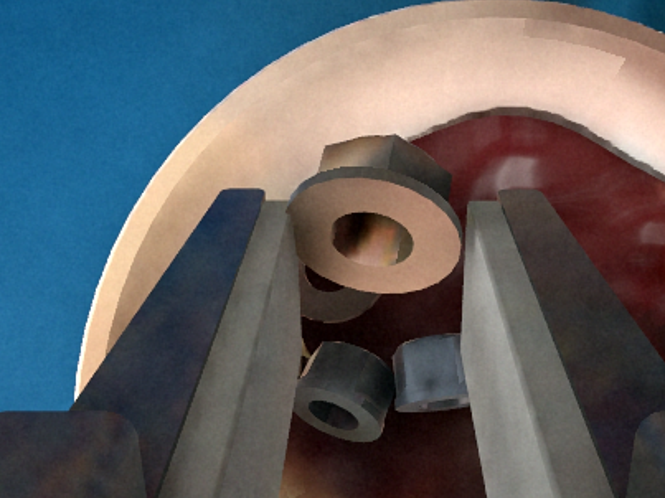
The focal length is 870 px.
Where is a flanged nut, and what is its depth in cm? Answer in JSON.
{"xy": [363, 200], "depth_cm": 7.8}
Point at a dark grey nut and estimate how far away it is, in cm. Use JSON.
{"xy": [358, 404], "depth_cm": 12.3}
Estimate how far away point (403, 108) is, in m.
0.14
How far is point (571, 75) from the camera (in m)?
0.12
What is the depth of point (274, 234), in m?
0.08
